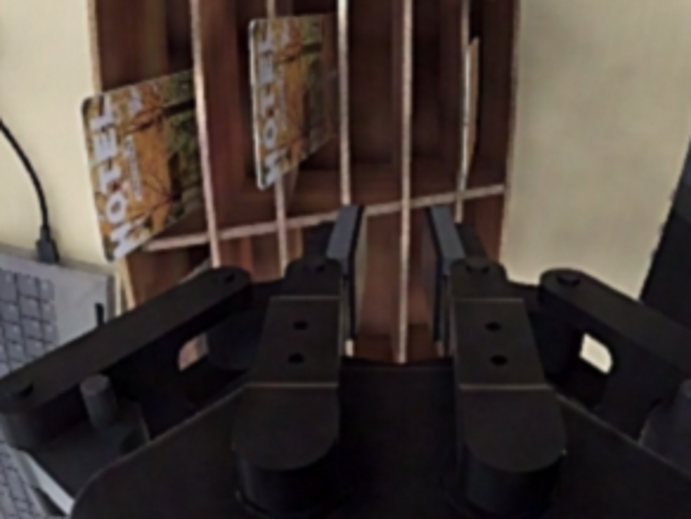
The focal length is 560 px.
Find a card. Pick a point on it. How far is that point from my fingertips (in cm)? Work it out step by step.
Where the fingertips would meet: at (393, 247), depth ≈ 15.4 cm
Card: at (294, 98), depth ≈ 20.0 cm
Forward = object depth − fingertip depth = 20.0 − 15.4 = 4.6 cm
Right of the fingertips ≈ -3.4 cm
Down from the fingertips ≈ -4.8 cm
Straight-line distance = √(forward² + right² + down²) = √(4.6² + (-3.4)² + (-4.8)²) = 7.5 cm
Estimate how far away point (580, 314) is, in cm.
9.8
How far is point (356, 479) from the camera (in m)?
0.06
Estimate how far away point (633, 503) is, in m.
0.06
